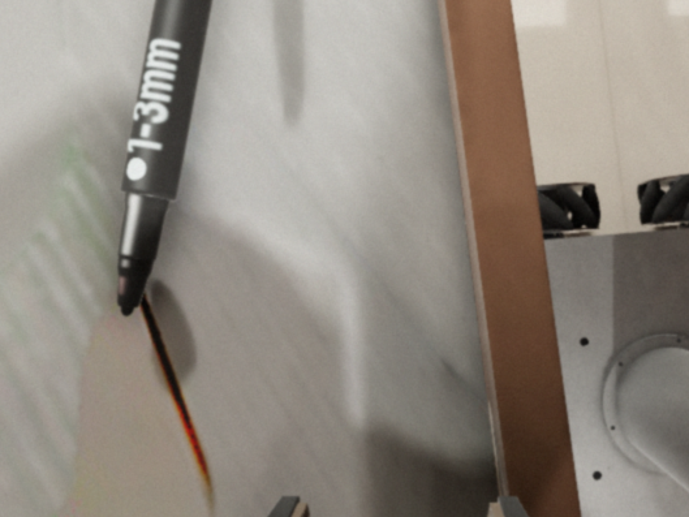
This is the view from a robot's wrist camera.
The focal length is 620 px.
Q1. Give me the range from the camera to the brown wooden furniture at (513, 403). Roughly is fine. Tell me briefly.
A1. I'd estimate 17 cm.

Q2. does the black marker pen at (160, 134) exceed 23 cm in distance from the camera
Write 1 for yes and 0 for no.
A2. 0

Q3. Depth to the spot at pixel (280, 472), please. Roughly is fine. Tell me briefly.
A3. Somewhere near 19 cm.

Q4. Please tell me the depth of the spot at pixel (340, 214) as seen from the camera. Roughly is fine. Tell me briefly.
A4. Estimated at 19 cm.

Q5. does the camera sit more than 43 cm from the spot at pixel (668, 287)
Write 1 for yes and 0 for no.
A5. 1

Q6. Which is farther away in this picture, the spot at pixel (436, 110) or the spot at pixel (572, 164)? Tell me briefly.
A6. Farther: the spot at pixel (572, 164)

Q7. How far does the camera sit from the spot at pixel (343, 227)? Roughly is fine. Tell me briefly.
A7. The depth is 19 cm.

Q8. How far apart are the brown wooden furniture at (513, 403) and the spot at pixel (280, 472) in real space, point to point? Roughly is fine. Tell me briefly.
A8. Just about 7 cm.

